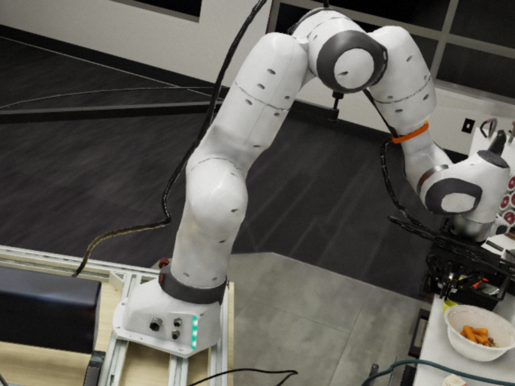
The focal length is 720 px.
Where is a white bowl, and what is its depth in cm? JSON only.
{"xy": [459, 319], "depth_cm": 154.1}
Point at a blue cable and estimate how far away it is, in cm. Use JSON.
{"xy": [498, 382], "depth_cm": 136.4}
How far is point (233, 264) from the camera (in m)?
3.354
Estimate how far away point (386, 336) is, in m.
3.040
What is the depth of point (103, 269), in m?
1.662
